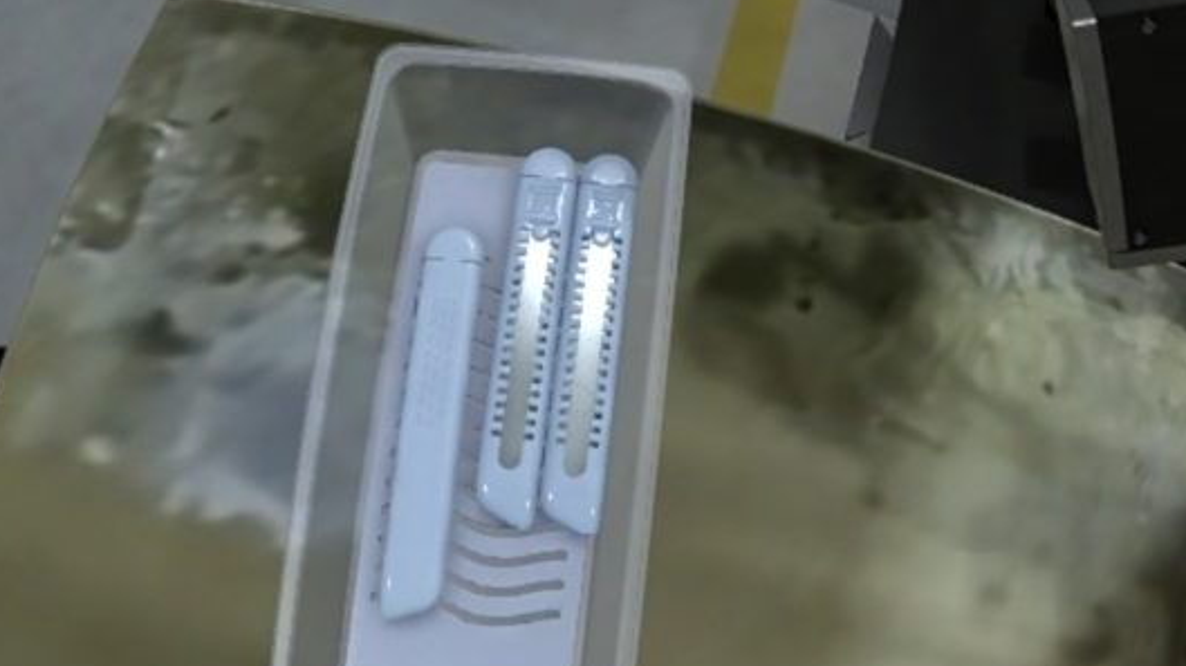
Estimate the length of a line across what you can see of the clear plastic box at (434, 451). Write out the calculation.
Physical size: about 12.0 cm
Edges: (300, 437), (656, 476)
Size in the image = sqrt((656 - 300)^2 + (476 - 437)^2) = 358 px
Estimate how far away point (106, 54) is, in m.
1.242
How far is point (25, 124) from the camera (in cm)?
121.9
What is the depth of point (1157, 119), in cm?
19.9
